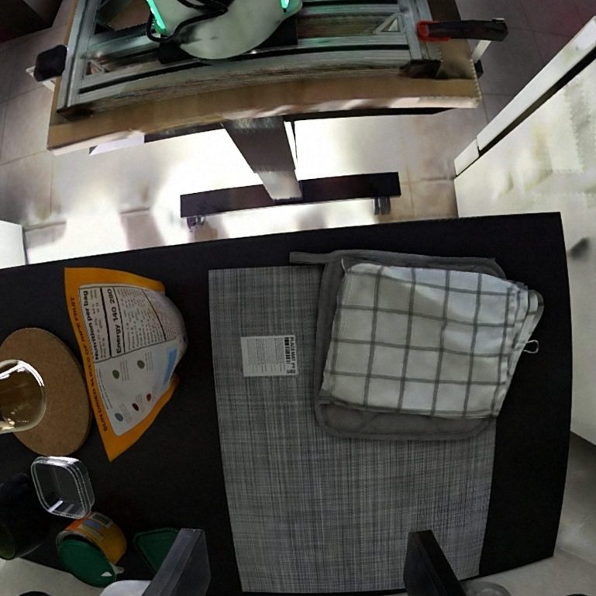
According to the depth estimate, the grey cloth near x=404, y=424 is 417 millimeters from the camera.
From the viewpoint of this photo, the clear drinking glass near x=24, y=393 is 386 millimeters away.
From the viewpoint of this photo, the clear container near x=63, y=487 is 460 millimeters away.
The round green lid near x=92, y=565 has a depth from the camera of 395 millimeters.
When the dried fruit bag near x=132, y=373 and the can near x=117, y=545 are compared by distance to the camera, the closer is the dried fruit bag.
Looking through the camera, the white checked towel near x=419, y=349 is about 411 millimeters away.
